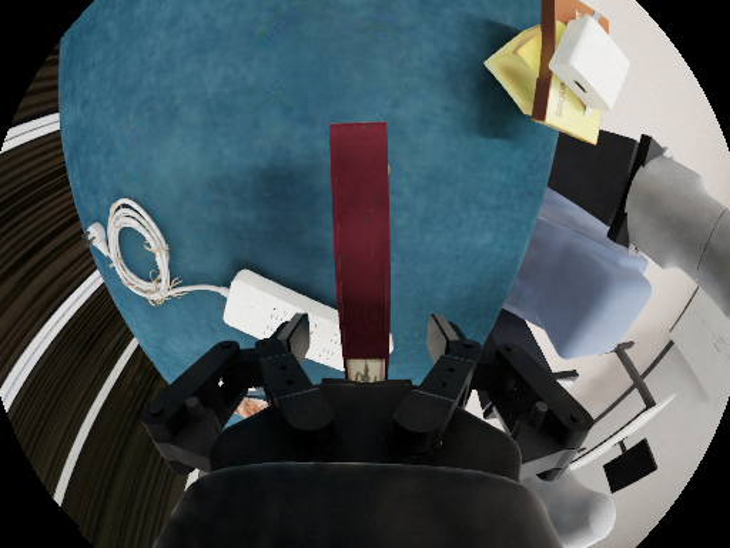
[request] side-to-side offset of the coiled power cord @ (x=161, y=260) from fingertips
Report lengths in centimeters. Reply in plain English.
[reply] The sideways correction needed to align the end effector with the coiled power cord @ (x=161, y=260) is 28.4 cm left.
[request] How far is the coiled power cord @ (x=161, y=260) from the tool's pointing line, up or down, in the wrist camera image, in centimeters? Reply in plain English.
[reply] From the hand camera's perspective, the coiled power cord @ (x=161, y=260) is offset from the gripper centerline by 2.0 cm up.
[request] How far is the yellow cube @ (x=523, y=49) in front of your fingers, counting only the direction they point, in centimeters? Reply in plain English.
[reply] Only counting the approach direction, the yellow cube @ (x=523, y=49) is forward of the fingertip plane by 1.2 cm.
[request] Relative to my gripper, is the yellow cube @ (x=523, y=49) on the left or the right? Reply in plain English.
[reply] Relative to the gripper, the yellow cube @ (x=523, y=49) is on the right.
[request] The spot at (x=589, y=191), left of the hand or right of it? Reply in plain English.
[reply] To line up with the spot at (x=589, y=191), the gripper must shift right.
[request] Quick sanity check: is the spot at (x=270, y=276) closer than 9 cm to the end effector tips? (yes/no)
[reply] No.
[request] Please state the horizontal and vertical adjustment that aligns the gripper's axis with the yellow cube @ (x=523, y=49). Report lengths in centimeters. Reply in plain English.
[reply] Aligning the claw with the yellow cube @ (x=523, y=49) in the gripper's own frame takes 11.4 cm right and 19.9 cm up.
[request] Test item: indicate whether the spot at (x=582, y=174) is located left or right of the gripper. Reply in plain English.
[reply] To line up with the spot at (x=582, y=174), the gripper must shift right.
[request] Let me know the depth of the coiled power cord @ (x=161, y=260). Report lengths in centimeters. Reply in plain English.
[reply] Relative to the camera, the coiled power cord @ (x=161, y=260) sits at a depth of 28.9 cm.
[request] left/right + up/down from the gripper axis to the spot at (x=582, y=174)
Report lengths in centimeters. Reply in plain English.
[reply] The alignment correction needed for the spot at (x=582, y=174) in the end effector's frame is 35.5 cm right and 15.7 cm up.
